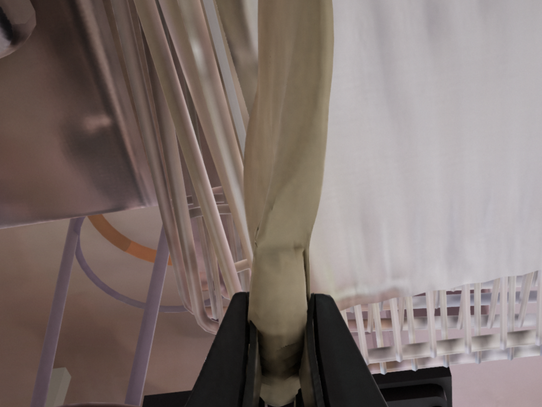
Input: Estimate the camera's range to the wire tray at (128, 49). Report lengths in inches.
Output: 9.3
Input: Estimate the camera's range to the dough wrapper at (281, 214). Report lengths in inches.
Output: 3.9
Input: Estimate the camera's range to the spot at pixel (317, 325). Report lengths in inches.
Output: 3.9
